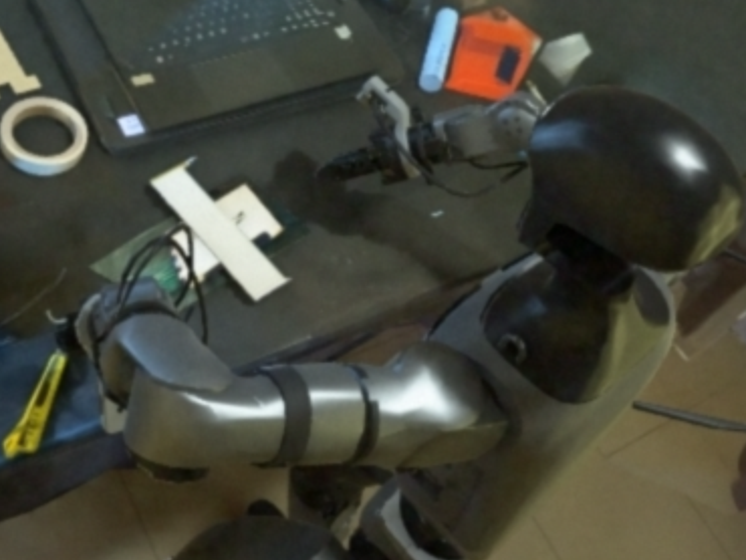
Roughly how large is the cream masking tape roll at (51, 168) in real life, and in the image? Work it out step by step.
Physical span ≈ 9.7 cm
Edge pixels: (0, 135), (86, 135)
Span in the image = 86 - 0 = 86 px
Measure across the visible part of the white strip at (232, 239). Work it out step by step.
Physical span ≈ 18.8 cm
Edge pixels: (171, 168), (275, 289)
Span in the image = sqrt((275 - 171)^2 + (289 - 168)^2) = 160 px
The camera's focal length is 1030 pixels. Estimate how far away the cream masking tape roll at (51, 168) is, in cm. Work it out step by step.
Depth = focal length * physical span / span in the image = 1030 * 9.7 / 86 = 116.2 cm
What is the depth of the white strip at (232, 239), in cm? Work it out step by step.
Depth = focal length * physical span / span in the image = 1030 * 18.8 / 160 = 121.0 cm
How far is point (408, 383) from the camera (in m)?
0.70
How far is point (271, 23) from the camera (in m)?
1.37
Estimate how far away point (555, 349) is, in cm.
74.1
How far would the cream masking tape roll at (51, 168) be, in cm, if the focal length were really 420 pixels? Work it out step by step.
Depth = focal length * physical span / span in the image = 420 * 9.7 / 86 = 47.4 cm
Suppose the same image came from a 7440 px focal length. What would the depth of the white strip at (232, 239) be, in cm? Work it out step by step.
Depth = focal length * physical span / span in the image = 7440 * 18.8 / 160 = 874.2 cm
